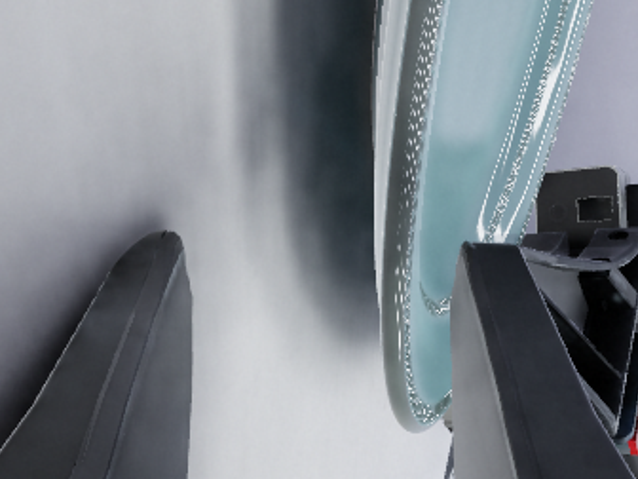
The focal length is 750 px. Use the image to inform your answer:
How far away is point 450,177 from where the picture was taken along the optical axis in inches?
7.04

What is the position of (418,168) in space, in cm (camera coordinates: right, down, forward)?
(1.2, -0.8, 8.8)

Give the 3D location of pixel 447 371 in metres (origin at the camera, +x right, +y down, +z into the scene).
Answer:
(0.031, 0.032, 0.177)

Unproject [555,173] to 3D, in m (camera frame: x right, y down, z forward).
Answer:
(0.116, -0.032, 0.362)

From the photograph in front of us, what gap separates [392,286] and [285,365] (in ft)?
0.139

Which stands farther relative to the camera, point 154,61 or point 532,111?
point 532,111

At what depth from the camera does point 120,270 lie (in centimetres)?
7.5

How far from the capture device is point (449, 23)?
138mm

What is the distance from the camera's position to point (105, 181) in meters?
0.071

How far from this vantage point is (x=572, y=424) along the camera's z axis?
0.195 ft

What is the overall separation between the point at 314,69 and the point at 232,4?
0.089 ft

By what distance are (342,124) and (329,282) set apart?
32 mm

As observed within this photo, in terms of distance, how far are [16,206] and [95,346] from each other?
0.014m

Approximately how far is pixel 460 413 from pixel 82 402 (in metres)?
0.040

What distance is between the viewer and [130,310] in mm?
71

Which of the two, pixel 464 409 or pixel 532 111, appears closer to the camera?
pixel 464 409

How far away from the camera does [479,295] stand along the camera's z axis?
72 millimetres

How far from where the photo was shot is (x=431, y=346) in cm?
15.6

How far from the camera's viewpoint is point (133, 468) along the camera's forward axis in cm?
6.4

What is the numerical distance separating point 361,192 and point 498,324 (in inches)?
3.17
